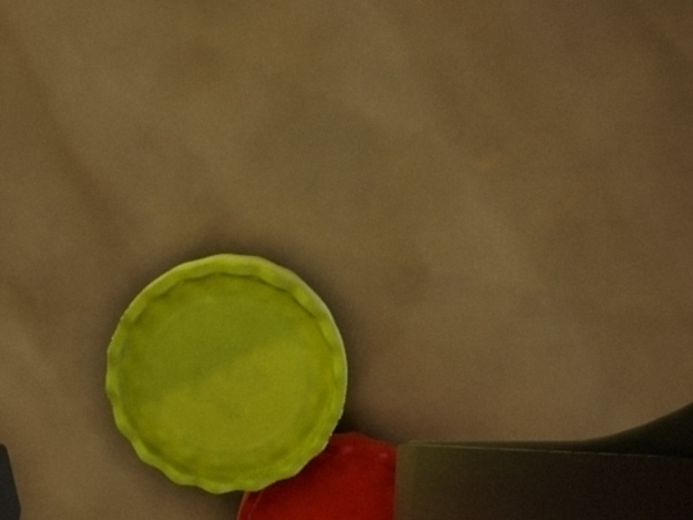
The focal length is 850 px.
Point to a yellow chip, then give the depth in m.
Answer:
(244,356), 0.112 m

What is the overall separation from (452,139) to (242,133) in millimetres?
31

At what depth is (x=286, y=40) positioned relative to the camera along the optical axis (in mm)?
120

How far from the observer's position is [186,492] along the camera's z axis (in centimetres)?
13.3

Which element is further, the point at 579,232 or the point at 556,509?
the point at 579,232

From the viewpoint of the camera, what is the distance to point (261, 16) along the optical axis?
0.120m

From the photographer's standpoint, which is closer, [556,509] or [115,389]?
[556,509]

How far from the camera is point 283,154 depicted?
123 mm

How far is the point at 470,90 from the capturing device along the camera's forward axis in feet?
0.402

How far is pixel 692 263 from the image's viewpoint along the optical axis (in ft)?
0.420

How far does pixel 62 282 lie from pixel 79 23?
3.8cm

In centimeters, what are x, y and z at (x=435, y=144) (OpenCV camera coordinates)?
(1.3, -1.7, 12.4)

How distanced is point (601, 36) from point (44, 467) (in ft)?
0.348

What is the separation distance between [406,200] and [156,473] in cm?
5.8

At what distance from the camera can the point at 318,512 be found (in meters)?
0.129

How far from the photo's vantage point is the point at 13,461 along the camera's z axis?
5.17 inches

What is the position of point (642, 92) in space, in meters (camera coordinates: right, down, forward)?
(0.043, -0.024, 0.123)
